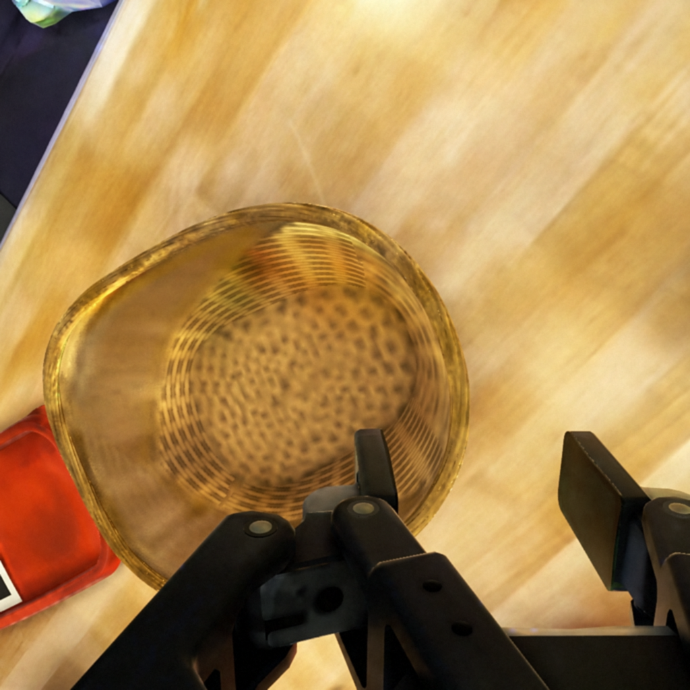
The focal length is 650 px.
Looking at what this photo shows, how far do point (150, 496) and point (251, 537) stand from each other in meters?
0.255

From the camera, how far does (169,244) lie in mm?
274

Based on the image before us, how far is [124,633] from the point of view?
88 millimetres

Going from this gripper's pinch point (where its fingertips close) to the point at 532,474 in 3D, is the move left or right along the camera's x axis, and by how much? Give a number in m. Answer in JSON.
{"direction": "right", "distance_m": 0.056}

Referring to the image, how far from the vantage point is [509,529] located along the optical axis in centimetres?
31.5

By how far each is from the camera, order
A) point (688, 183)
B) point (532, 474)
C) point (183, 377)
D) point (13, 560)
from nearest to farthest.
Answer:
point (688, 183) → point (532, 474) → point (183, 377) → point (13, 560)

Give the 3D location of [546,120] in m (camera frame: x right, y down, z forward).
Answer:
(0.086, -0.097, 0.279)

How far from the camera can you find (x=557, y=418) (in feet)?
0.976

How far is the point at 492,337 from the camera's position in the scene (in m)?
0.303

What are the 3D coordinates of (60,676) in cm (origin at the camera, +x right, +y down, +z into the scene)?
(-20.3, 23.7, 46.5)

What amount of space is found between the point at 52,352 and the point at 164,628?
24.7cm

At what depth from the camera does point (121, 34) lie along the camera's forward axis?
35.8 cm

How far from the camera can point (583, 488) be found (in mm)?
150

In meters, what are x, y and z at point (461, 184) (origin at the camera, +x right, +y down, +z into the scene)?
(0.054, -0.073, 0.298)

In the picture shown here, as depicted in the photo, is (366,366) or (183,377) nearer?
(366,366)

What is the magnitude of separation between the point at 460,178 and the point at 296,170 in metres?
0.084

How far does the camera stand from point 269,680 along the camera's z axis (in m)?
0.111

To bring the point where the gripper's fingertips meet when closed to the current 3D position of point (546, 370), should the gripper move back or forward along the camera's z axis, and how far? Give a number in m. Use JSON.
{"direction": "forward", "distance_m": 0.128}

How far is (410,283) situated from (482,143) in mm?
99

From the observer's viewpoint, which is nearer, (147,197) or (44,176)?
(147,197)

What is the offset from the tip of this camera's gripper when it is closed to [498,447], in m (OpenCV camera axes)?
(0.041, 0.019, 0.143)

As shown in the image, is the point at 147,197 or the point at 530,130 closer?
the point at 530,130

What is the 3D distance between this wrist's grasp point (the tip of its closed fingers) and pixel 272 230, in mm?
142

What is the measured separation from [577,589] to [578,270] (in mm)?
150

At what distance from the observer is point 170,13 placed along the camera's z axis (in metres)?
0.344

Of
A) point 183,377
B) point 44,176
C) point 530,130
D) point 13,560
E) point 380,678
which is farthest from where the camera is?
point 13,560

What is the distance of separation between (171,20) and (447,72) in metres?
0.155
